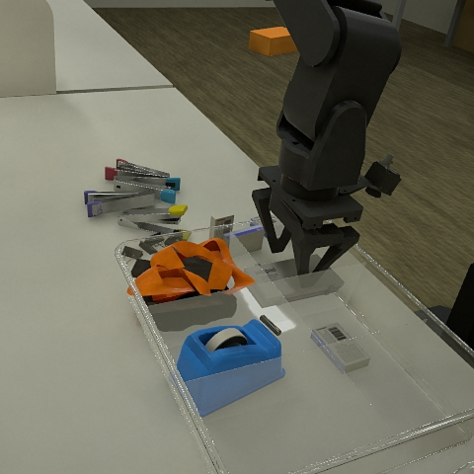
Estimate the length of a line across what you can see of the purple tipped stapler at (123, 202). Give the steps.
Actual span ~ 9.5 cm
Edge pixels: (84, 203), (154, 202)
Span in pixels = sqrt((154 - 84)**2 + (203 - 202)**2) = 70 px
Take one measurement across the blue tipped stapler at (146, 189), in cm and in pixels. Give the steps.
Actual span ~ 8.8 cm
Edge pixels: (113, 188), (174, 191)
Span in pixels = sqrt((174 - 113)**2 + (191 - 188)**2) = 61 px
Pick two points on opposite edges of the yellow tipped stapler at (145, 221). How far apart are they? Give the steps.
Actual span ~ 8.2 cm
Edge pixels: (118, 224), (180, 218)
Span in pixels = sqrt((180 - 118)**2 + (224 - 218)**2) = 62 px
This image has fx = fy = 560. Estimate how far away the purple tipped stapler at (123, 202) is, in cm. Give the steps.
Distance = focal length * actual span / span in pixels = 560 * 9.5 / 70 = 76.0 cm
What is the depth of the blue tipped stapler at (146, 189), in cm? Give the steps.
Distance = focal length * actual span / span in pixels = 560 * 8.8 / 61 = 80.8 cm
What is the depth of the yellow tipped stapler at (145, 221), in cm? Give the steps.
Distance = focal length * actual span / span in pixels = 560 * 8.2 / 62 = 74.1 cm
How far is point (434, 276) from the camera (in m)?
1.981
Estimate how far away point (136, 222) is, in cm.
70.0
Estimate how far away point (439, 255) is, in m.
2.098
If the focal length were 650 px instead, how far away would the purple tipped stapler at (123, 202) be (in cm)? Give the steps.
Distance = focal length * actual span / span in pixels = 650 * 9.5 / 70 = 88.2 cm
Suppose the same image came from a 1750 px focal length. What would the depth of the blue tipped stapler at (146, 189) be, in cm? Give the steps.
Distance = focal length * actual span / span in pixels = 1750 * 8.8 / 61 = 252.5 cm
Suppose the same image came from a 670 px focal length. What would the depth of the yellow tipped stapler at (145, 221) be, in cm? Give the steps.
Distance = focal length * actual span / span in pixels = 670 * 8.2 / 62 = 88.6 cm
